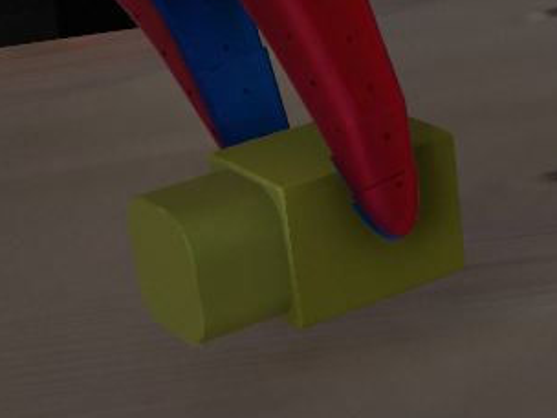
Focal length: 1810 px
Operator: Estimate how far the surface at (272, 94) lies from the surface at (85, 382) in the physical scene.
Robot: Between the surface at (85, 382) and the surface at (272, 94), the distance is 8.9 centimetres.
Operator: At what distance from the camera does the surface at (222, 340) appear?
Robot: The camera is separated from the surface at (222, 340) by 44.2 centimetres.
Operator: Of the surface at (85, 382) and the surface at (68, 2), which sits deeper in the scene?
Robot: Measured from the camera, the farther of the surface at (85, 382) and the surface at (68, 2) is the surface at (68, 2).
Operator: Which one is more distant from the lens: the surface at (272, 94) or the surface at (535, 134)?
Robot: Seen from the camera, of the surface at (272, 94) and the surface at (535, 134) the further one is the surface at (535, 134).
Operator: Along the viewing direction, how far away is the surface at (193, 167)?
Robot: The estimated depth of the surface at (193, 167) from the camera is 54.4 centimetres.
